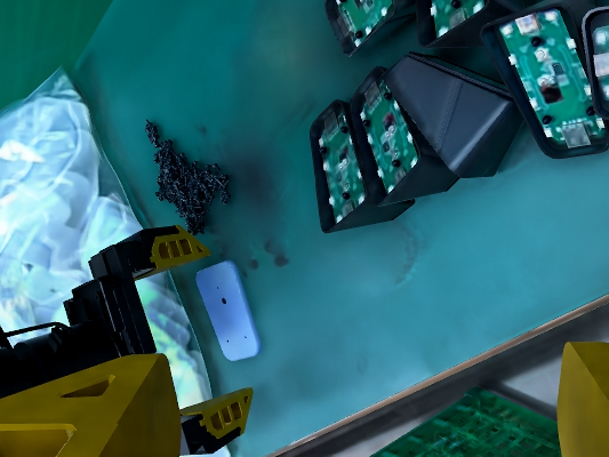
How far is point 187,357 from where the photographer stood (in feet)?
2.05

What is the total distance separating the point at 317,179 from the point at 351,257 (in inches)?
2.42

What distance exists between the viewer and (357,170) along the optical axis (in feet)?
1.44

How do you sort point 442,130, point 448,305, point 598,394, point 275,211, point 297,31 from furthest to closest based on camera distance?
point 275,211, point 297,31, point 448,305, point 442,130, point 598,394

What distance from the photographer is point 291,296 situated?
1.797ft

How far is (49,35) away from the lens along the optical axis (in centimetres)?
71.5

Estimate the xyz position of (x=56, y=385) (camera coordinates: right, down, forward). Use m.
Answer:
(-0.028, 0.017, 0.092)

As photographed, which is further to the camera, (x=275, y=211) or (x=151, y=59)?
(x=151, y=59)

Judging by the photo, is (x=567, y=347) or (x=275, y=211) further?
(x=275, y=211)

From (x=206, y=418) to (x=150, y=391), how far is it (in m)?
0.44

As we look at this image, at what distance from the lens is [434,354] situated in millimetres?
470

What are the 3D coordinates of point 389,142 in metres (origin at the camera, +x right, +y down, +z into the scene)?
(0.043, -0.044, 0.422)

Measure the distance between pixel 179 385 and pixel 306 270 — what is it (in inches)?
6.33

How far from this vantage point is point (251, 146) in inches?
21.32

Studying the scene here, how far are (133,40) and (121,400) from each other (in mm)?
555

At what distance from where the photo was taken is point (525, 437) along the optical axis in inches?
50.42

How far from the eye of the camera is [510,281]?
1.384 ft
